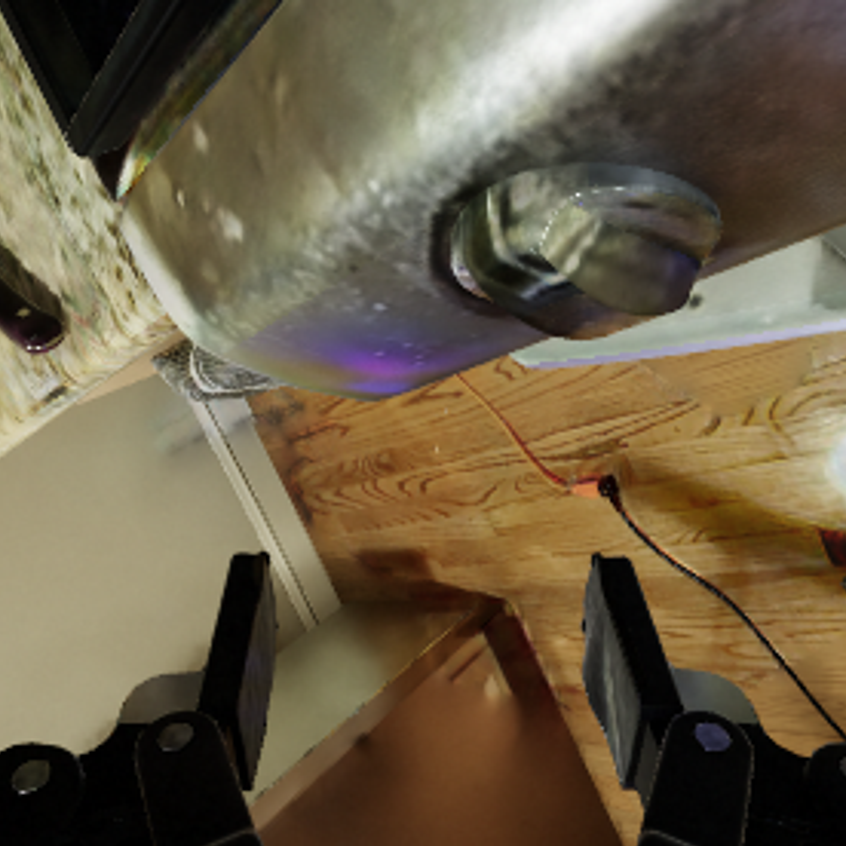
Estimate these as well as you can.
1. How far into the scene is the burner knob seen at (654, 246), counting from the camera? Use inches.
It's about 5.7 inches away.
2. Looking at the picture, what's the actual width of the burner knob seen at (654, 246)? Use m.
Maybe 0.050 meters.
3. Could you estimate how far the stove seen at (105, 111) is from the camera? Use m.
It's 0.179 meters away.
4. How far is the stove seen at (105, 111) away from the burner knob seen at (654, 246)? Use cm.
About 12.6 centimeters, straight-line.
